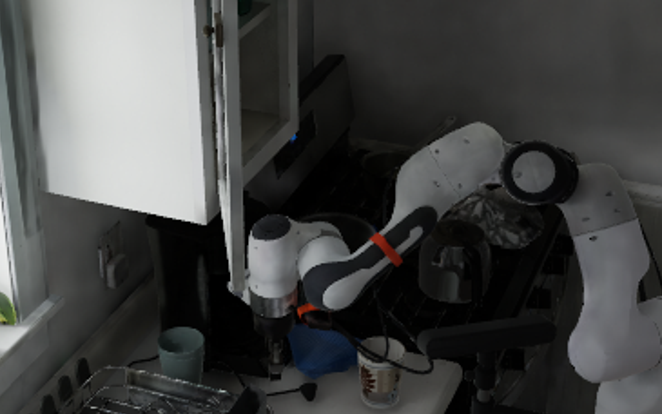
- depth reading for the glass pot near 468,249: 8.7 ft.
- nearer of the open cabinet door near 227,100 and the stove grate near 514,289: The open cabinet door.
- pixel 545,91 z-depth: 10.5 ft.
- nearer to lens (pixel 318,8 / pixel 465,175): Pixel 465,175.
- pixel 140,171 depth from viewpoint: 7.0 ft.
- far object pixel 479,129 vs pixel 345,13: Pixel 345,13.
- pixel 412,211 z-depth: 7.4 ft.
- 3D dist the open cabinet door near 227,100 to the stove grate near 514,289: 4.0 ft.
